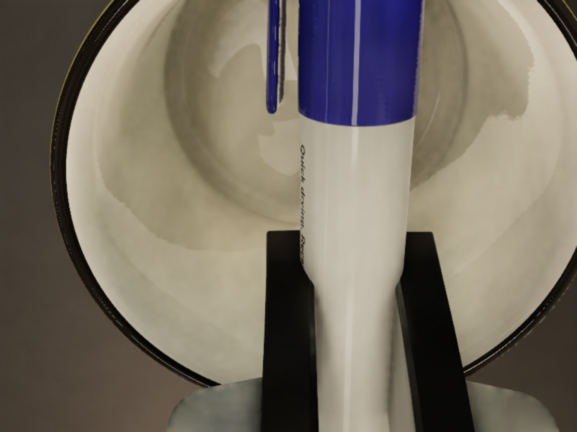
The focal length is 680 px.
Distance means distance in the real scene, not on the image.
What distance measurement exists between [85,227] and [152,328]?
0.025 m

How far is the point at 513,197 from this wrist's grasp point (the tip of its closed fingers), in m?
0.052

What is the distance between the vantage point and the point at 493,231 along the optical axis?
0.148m

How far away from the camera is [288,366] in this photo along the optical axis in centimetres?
8.6

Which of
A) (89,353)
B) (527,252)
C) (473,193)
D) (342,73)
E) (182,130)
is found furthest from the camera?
(89,353)

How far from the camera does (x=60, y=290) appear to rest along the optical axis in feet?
0.755

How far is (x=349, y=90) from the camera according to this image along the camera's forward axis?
8.2 cm

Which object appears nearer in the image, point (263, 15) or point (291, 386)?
point (291, 386)

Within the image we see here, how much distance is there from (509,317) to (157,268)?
0.072 m

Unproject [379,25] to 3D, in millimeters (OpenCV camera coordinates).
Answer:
(10, -22, 79)

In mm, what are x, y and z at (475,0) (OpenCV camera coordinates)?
(36, -41, 131)

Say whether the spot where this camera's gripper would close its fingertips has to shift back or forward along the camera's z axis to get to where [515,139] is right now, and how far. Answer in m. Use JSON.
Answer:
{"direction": "forward", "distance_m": 0.035}

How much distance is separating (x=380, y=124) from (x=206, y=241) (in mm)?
93

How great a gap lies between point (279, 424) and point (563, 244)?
0.232ft

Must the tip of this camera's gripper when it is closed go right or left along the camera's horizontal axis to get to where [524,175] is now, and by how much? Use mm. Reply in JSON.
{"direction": "right", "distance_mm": 39}

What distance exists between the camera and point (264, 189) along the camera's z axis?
20.1 centimetres

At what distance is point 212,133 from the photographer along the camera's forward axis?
194 millimetres

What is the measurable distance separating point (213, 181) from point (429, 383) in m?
0.121

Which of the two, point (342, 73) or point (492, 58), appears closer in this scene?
point (342, 73)

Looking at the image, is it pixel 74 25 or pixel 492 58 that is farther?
pixel 74 25

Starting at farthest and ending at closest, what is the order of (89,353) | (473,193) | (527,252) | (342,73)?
(89,353) → (473,193) → (527,252) → (342,73)

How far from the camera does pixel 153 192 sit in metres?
0.158

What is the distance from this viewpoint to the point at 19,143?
0.206 m

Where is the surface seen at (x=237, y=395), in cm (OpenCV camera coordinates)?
(-0.6, 2.3, 8.6)

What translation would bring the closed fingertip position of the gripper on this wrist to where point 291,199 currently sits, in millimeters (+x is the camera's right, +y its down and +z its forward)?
(-9, -15, 91)

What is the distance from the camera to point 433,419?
0.081 meters
